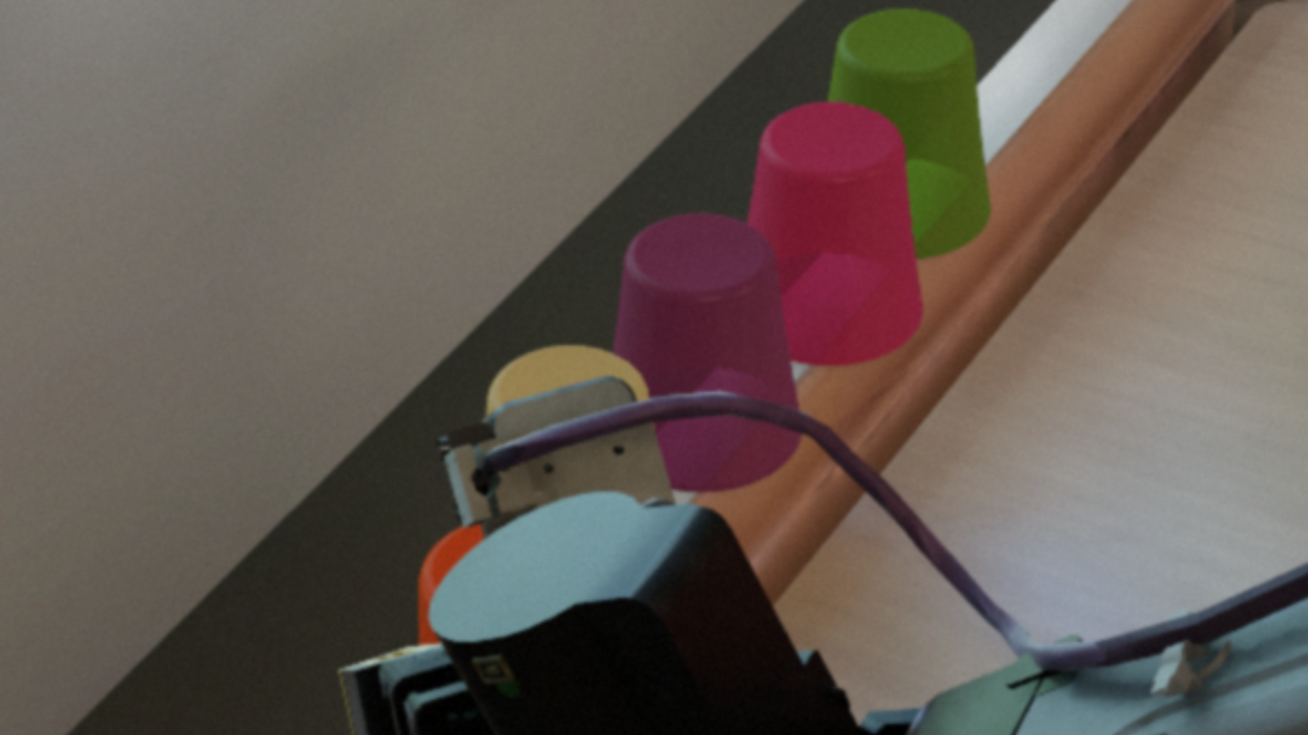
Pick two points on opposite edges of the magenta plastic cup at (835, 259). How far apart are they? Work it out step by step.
Physical size ~ 10.5 cm
Endpoints: (817, 101), (847, 364)
Size in the image = sqrt((847 - 817)**2 + (364 - 101)**2) = 265 px
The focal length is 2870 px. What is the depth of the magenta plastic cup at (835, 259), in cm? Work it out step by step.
Distance from the camera = focal length * physical size / size in the image = 2870 * 10.5 / 265 = 113.7 cm
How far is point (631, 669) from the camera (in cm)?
64.8
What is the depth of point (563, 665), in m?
0.648
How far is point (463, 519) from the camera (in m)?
0.743
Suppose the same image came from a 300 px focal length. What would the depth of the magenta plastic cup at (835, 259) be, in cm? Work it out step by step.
Distance from the camera = focal length * physical size / size in the image = 300 * 10.5 / 265 = 11.9 cm
